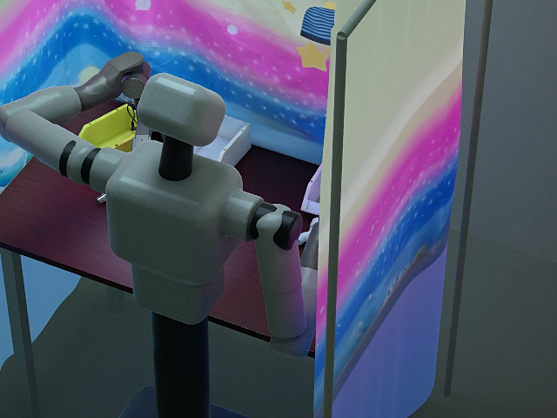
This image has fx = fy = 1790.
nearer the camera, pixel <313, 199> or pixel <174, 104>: pixel <174, 104>
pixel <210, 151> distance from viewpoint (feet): 15
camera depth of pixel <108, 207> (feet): 12
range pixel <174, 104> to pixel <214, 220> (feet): 1
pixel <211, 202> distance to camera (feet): 12
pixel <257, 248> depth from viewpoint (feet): 12
